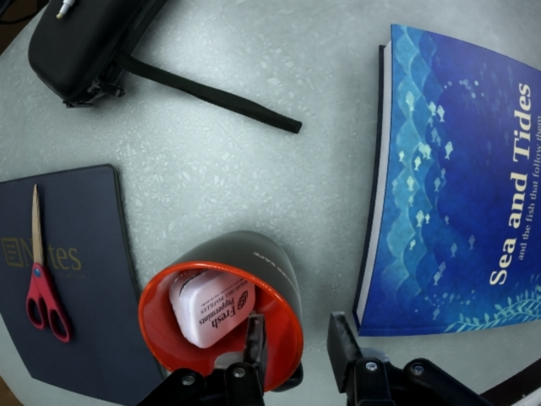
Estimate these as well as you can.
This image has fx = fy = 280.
[request] What's the range from the camera to the black zip case at (95, 57)? (in centimeters) Number only.
[reply] 15
[request] Give me the range from the camera to the spot at (303, 189). (in centimeters) Number only.
[reply] 19
[request] how far is it the black zip case at (95, 57) to the red scissors at (51, 299)
(in centimeters) Number only.
[reply] 24
[request] How far from the camera would you say the red scissors at (51, 299) is? (in centimeters) Number only.
[reply] 21
[request] Please identify which of the spot at (292, 139) and the spot at (277, 359) is nearest the camera.
[reply] spot at (277, 359)
[request] For the log: distance between the spot at (428, 117) and the spot at (39, 84)? (in centimeters) Number only.
[reply] 35
[request] What's the 3D distance the spot at (490, 209) to the spot at (277, 359)? (in centimeters) Number only.
[reply] 17
